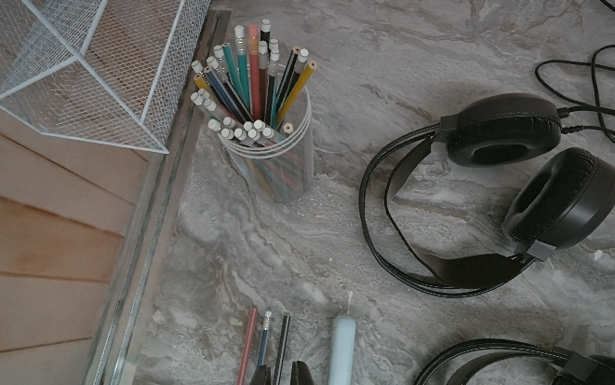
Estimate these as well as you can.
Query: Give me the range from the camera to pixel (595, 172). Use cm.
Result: 28.1
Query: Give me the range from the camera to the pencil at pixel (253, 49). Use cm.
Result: 24.5
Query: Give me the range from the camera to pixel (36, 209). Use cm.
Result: 29.7
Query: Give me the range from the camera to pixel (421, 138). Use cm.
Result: 36.9
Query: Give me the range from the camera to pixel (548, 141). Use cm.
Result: 30.9
